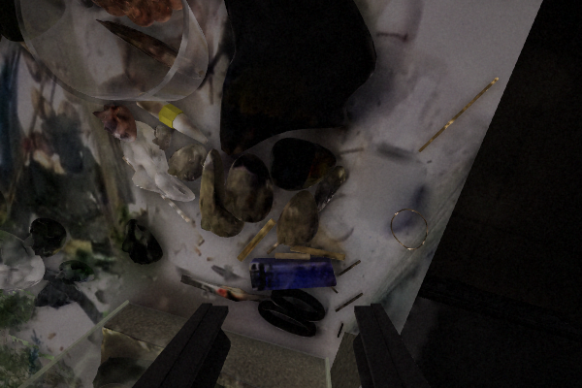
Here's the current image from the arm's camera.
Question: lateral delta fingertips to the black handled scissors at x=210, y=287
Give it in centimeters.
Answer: 10.0 left

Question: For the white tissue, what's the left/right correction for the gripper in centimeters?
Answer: 15.4 left

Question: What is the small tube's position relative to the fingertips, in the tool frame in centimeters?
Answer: 12.7 left; 11.6 up; 13.5 forward

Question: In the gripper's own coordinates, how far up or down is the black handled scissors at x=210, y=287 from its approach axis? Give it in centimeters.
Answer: 6.9 down

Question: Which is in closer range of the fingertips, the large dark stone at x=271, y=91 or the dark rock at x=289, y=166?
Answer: dark rock

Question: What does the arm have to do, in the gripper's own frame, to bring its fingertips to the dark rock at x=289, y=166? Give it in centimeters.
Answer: 1.0 left; 6.5 up; 11.7 forward

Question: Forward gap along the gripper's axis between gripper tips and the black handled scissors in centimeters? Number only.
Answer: 14.5

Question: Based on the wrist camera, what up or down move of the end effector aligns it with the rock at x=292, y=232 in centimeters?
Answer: 0.2 up

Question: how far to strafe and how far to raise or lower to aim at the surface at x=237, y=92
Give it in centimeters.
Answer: 5.8 left; 13.1 up

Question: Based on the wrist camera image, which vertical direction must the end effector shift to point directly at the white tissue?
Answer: up

